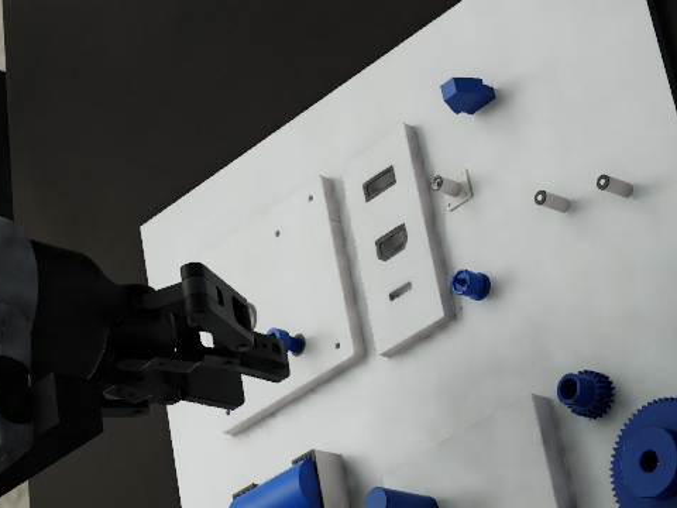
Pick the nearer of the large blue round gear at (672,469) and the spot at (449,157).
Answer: the large blue round gear at (672,469)
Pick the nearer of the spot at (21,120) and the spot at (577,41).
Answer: the spot at (577,41)
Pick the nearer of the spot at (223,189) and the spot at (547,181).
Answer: the spot at (547,181)
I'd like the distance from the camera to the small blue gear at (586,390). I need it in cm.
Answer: 113 centimetres
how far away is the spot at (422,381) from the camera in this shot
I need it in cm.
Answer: 124 centimetres
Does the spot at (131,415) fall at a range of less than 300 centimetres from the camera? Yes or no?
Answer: yes
